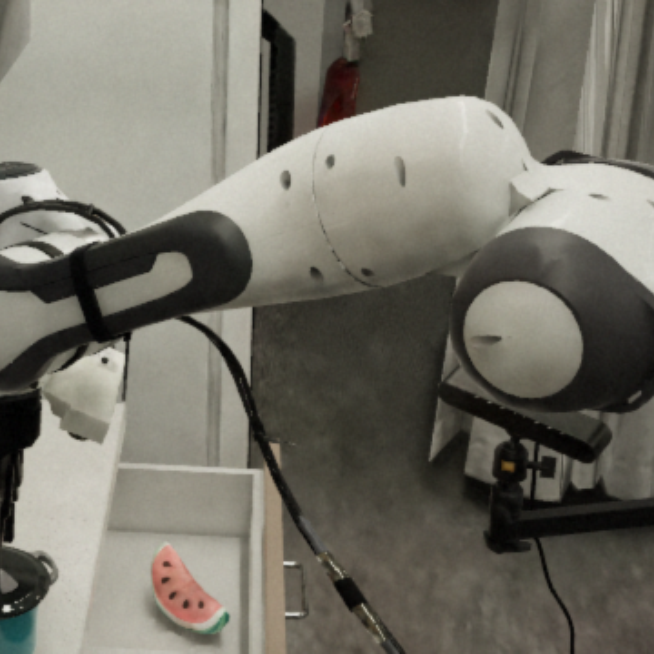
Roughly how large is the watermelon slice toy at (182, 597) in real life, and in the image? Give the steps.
True size ≈ 11.5 cm
Edge pixels: (150, 561), (214, 633)
Apparent size = √((214 - 150)² + (633 - 561)²) = 96 px
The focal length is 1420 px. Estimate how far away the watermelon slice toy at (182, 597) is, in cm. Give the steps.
Distance = focal length × true size / apparent size = 1420 × 11.5 / 96 = 170.1 cm
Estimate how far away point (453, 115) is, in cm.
83.4
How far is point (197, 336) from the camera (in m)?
1.822
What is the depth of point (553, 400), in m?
0.772
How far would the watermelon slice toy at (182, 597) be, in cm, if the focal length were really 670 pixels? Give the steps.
Distance = focal length × true size / apparent size = 670 × 11.5 / 96 = 80.3 cm
